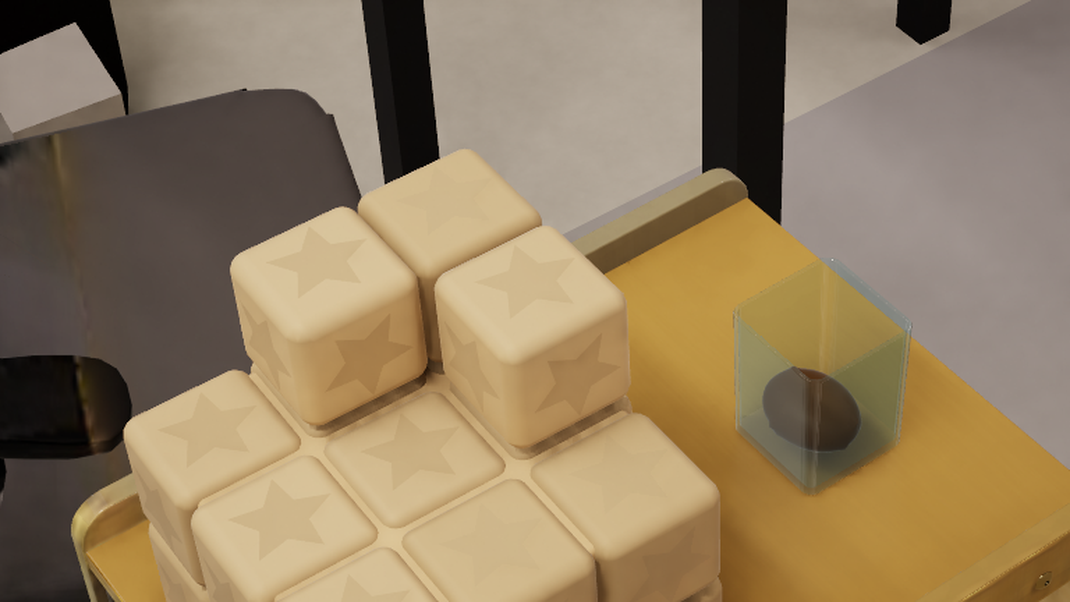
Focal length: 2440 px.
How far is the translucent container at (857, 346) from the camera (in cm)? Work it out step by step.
Actual size ≈ 9.5 cm
Opposite edges: (770, 286), (874, 459)
Size in pixels = √((874 − 770)² + (459 − 286)²) = 202 px
Depth = focal length × actual size / size in pixels = 2440 × 9.5 / 202 = 114.8 cm
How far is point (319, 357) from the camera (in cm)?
96.0
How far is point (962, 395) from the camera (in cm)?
114.6
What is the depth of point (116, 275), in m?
1.918
